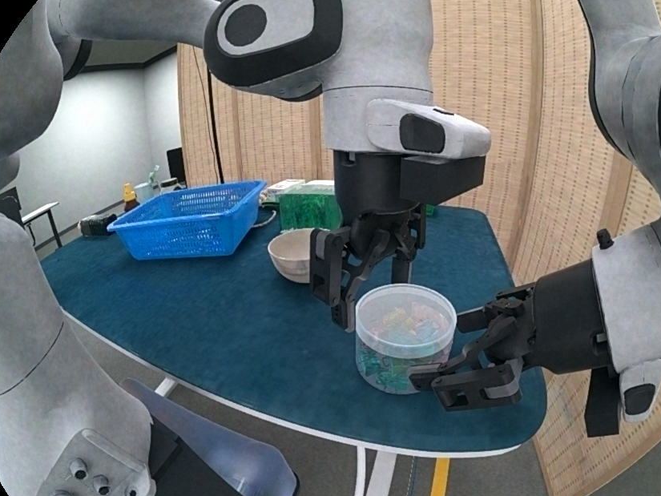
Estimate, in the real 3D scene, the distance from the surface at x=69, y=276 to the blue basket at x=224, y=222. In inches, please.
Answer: 20.4
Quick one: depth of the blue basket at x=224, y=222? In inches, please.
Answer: 20.1
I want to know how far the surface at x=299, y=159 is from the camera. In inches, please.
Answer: 58.4
